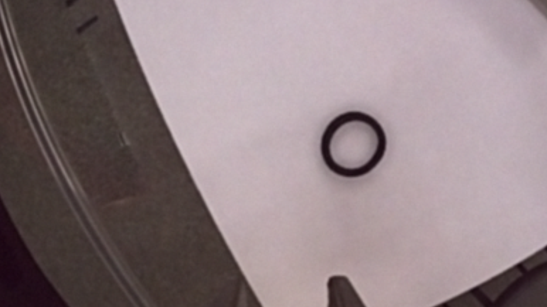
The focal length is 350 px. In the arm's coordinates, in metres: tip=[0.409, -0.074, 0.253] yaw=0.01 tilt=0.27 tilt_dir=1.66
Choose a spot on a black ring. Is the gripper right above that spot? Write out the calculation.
Black ring: at (381, 146)
Going straight down, the gripper lands at: (290, 156)
Offset right in the picture ≈ 0.065 m
Offset up in the picture ≈ 0.010 m
Picture right, in the arm's axes = (cos(yaw), sin(yaw)) = (cos(0.01), sin(0.01)) = (1.000, 0.010)
Picture up, in the arm's axes = (-sin(yaw), cos(yaw)) = (-0.010, 1.000)
Move = offset right × picture right + offset up × picture up = 0.065 × (1.000, 0.010) + 0.010 × (-0.010, 1.000) = (0.065, 0.011) m
Target = tip + move = (0.409, -0.074) + (0.065, 0.011) = (0.474, -0.063) m
Distance to move = √(0.065² + 0.011²) = 0.066 m
Lined up (within 0.02 m)? 0.066 ≥ 0.02, so no
